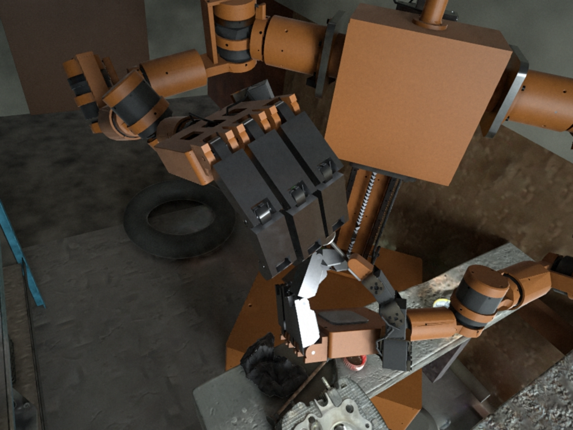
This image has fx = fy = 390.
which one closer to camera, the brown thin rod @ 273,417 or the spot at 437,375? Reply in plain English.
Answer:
The brown thin rod @ 273,417, by the look of it.
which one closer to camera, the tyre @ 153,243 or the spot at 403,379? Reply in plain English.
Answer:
The spot at 403,379, by the look of it.
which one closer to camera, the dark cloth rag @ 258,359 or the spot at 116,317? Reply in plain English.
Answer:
The dark cloth rag @ 258,359, by the look of it.
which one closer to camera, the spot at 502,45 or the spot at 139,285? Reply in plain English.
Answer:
The spot at 502,45, by the look of it.
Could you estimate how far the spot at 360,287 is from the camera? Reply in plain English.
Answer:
Estimated at 1.4m.
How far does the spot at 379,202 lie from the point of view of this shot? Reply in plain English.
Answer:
Roughly 1.3m from the viewpoint.
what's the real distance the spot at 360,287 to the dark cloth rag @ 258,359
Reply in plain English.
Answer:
It's about 0.7m.
